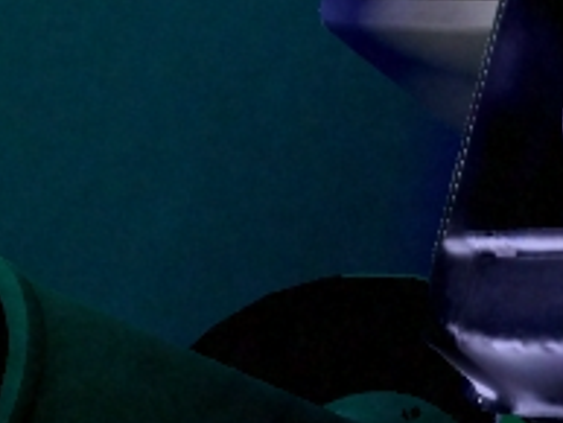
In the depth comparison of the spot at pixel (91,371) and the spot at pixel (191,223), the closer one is the spot at pixel (91,371).
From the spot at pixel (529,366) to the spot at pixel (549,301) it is 1 centimetre.
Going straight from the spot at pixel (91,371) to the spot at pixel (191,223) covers 98 centimetres.
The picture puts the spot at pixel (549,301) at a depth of 16 centimetres.
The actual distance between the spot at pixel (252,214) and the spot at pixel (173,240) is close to 12 centimetres.
